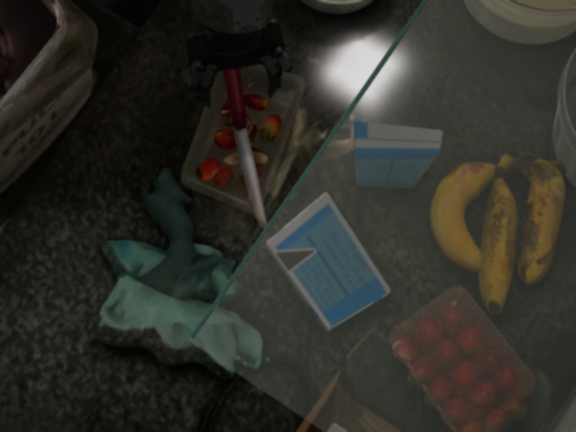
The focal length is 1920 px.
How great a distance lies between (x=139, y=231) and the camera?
6.364 feet

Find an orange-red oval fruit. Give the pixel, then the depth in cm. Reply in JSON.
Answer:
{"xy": [269, 124], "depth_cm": 194.8}

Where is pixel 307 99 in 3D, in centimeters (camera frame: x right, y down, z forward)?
(2.0, -12.0, 198.0)

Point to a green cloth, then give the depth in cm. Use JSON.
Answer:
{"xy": [165, 314], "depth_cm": 188.1}

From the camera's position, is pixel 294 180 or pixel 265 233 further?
pixel 294 180

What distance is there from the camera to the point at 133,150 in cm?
196.1

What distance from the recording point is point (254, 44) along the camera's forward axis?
5.835ft

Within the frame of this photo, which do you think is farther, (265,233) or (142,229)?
(142,229)

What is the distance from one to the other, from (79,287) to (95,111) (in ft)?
0.608

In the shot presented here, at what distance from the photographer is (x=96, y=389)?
6.230 ft

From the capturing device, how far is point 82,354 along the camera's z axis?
190.7 centimetres

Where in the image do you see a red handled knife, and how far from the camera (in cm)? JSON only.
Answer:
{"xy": [238, 120], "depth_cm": 192.9}

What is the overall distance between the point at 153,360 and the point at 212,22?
381 millimetres

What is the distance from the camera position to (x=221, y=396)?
1894 mm

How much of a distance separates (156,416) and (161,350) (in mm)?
69

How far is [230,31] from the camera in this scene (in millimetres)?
1674

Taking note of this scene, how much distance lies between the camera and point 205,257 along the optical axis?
1910 mm

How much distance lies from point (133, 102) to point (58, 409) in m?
0.325

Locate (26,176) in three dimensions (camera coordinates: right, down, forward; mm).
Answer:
(-265, -40, 1951)
